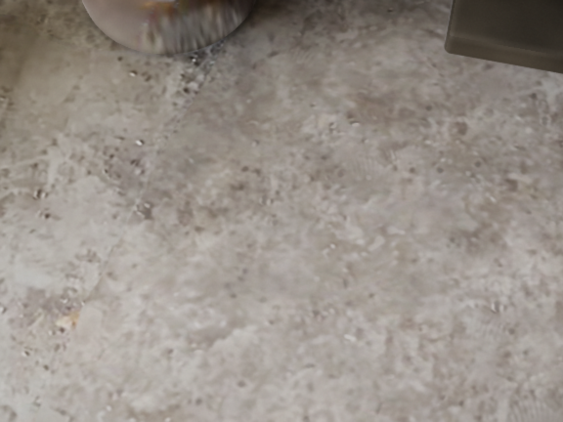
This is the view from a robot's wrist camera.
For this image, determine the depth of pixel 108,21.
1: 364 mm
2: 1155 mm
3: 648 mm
2
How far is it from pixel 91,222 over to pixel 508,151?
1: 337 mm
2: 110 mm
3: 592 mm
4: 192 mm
3
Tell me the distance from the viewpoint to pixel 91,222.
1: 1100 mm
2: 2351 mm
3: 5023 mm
1
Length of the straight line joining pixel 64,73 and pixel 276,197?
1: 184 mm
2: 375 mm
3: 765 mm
2
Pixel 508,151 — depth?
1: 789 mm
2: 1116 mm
2
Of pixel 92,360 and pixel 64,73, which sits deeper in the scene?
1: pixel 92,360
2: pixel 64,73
2
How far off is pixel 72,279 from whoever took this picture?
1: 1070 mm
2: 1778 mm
1
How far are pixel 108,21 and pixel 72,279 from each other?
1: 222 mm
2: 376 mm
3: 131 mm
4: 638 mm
2
